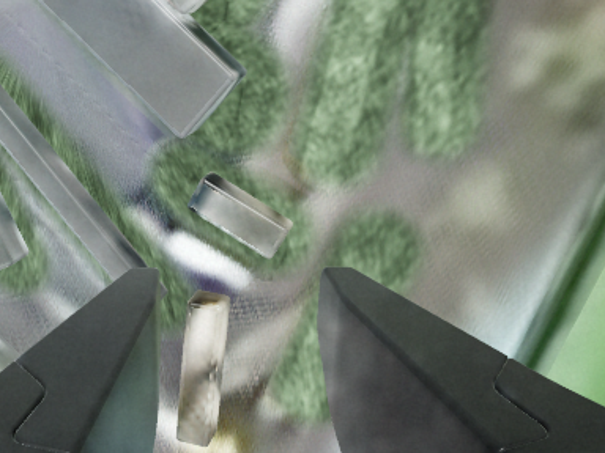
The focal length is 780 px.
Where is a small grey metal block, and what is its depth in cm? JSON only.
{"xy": [216, 200], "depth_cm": 17.8}
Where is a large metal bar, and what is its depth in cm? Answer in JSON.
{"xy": [137, 38], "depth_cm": 16.7}
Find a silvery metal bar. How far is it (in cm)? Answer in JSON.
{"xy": [3, 244], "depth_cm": 19.6}
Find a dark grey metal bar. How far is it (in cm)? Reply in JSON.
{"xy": [98, 224], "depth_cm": 18.9}
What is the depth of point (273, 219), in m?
0.177
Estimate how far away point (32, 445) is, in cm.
6.0
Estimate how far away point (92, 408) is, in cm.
6.6
